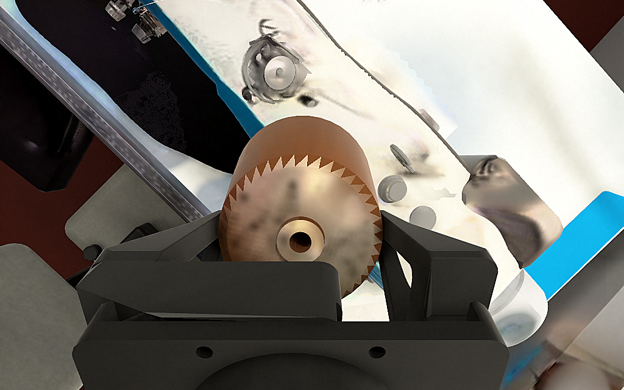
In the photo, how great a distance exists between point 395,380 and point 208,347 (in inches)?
1.81

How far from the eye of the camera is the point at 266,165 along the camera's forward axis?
0.171m

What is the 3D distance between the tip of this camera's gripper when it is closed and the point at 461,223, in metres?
0.201

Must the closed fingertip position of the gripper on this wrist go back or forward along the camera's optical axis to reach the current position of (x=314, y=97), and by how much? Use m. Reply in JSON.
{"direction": "forward", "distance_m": 0.135}

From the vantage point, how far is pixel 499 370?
0.335ft

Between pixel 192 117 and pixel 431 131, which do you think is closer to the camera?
pixel 431 131

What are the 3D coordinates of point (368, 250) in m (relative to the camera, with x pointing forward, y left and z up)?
(0.177, -0.024, -0.023)

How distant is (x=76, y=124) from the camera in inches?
24.57

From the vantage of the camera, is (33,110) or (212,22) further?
(33,110)

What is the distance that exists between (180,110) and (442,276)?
490 millimetres

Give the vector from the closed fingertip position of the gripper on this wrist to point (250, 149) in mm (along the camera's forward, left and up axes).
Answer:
(19, 27, 36)

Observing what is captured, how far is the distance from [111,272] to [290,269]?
0.162 ft

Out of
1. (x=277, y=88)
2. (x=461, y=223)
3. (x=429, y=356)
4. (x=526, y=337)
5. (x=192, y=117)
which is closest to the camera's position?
(x=429, y=356)

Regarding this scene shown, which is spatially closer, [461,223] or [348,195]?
[348,195]

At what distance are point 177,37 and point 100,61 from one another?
0.850ft

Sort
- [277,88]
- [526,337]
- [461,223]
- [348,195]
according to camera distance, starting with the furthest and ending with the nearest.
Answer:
[526,337]
[461,223]
[277,88]
[348,195]

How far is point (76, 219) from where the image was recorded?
114.5 cm

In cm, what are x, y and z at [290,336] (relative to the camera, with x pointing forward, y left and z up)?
(9.8, 0.5, -3.2)

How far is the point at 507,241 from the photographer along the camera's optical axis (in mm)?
361

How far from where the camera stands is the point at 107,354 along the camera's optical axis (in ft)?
0.326

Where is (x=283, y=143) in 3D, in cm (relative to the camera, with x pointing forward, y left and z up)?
(19.2, 1.3, 2.3)

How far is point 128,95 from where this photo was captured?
1.786 feet

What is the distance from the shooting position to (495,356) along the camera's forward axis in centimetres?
10.0

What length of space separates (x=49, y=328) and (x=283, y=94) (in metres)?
0.318

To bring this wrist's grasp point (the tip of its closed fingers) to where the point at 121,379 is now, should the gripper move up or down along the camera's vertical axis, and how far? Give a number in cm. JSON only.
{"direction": "down", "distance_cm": 3.2}

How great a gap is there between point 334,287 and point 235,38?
27.2 cm

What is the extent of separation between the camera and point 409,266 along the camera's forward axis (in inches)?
13.98
